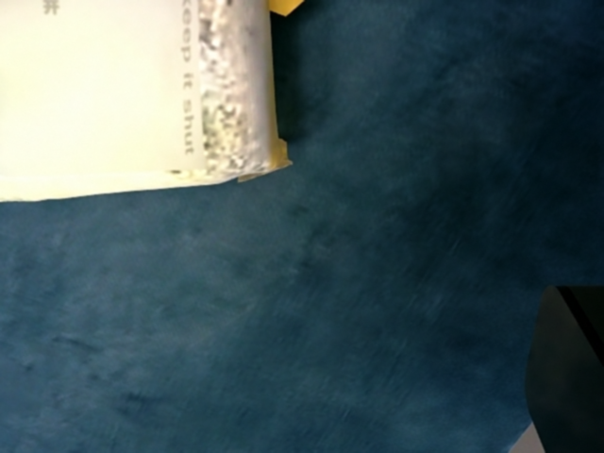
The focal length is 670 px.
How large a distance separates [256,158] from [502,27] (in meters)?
0.10

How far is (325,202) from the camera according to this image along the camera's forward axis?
27.5cm

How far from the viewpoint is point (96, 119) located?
20.3 cm

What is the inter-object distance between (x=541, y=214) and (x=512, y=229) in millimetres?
13

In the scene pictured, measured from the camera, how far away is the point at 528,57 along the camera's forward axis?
244 mm

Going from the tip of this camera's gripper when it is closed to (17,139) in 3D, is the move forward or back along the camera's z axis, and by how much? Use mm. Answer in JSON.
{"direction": "forward", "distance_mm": 105}

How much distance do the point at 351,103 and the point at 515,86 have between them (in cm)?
6.2

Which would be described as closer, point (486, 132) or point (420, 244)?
point (486, 132)

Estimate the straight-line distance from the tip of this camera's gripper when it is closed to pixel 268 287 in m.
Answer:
0.20

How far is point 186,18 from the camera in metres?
0.19

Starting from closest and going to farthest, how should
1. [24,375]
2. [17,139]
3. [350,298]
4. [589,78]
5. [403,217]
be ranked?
[17,139], [589,78], [403,217], [350,298], [24,375]

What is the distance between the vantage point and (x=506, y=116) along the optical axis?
256 mm

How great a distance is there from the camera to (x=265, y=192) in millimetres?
273

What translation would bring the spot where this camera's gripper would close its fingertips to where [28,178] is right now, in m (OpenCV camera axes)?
(-0.077, -0.028, 0.112)

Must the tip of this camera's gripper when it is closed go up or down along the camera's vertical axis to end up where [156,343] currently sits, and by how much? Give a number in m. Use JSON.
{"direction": "down", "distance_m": 0.042}

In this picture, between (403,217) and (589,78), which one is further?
(403,217)

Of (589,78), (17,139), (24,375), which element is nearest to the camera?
(17,139)

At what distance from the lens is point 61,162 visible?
0.686 ft

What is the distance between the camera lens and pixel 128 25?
0.19 m

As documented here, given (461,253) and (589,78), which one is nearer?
(589,78)

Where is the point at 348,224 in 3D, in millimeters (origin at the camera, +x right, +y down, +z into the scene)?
(20, -1, 280)

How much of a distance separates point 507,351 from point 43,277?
21.4cm

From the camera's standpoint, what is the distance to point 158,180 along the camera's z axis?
0.21 m

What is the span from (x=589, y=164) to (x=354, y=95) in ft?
0.33

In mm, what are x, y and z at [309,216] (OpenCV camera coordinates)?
(3, -4, 278)

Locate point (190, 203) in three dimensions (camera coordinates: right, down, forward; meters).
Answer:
(-0.046, -0.010, 0.275)

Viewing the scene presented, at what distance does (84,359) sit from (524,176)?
0.708ft
